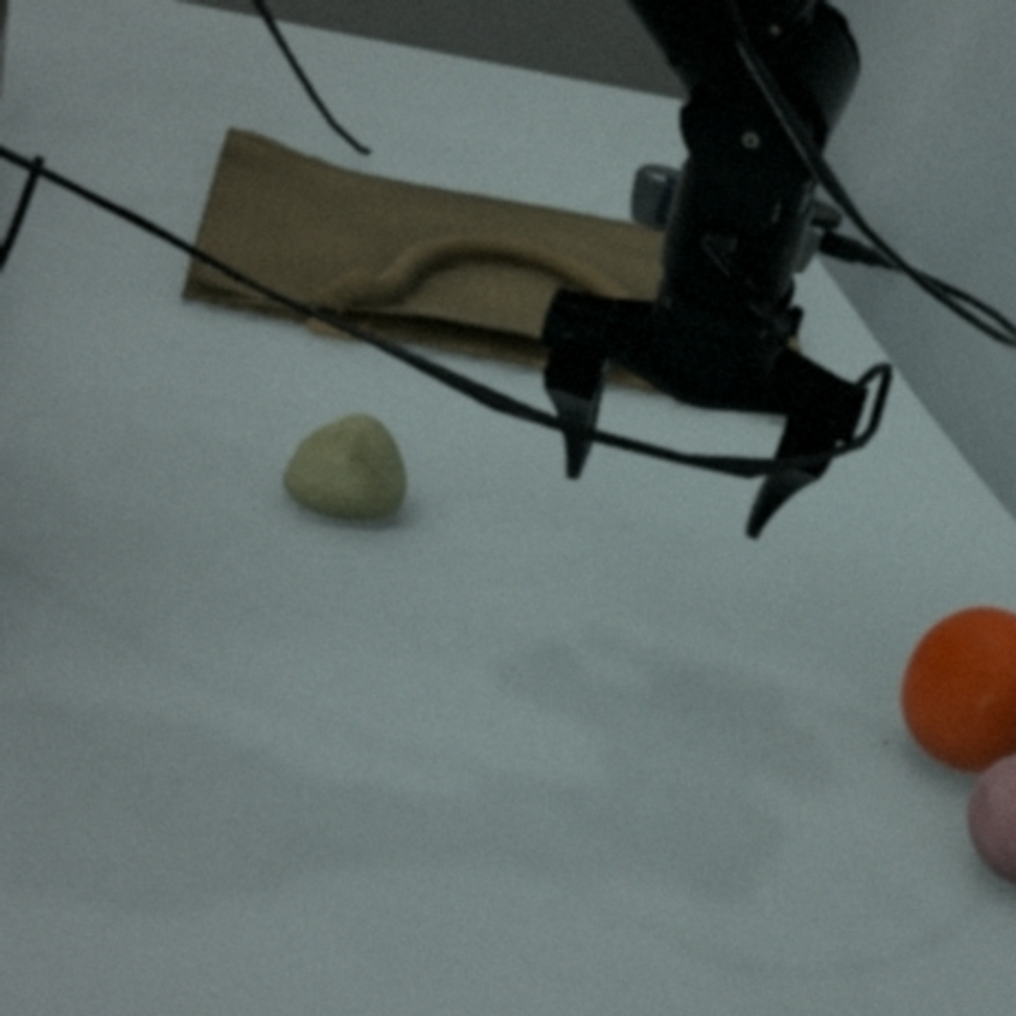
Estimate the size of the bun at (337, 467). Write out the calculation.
True size: about 5.8 cm
Edges: (287, 467), (405, 467)
Size in pixels = 405 - 287 = 118 px
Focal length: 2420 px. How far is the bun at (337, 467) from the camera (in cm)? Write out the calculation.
Depth = focal length * true size / size in pixels = 2420 * 5.8 / 118 = 118.9 cm
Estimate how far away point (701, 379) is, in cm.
103.3
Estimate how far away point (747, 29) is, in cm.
91.8
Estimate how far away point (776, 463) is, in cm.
102.8
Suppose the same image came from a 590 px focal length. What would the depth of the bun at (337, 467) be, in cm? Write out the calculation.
Depth = focal length * true size / size in pixels = 590 * 5.8 / 118 = 29.0 cm
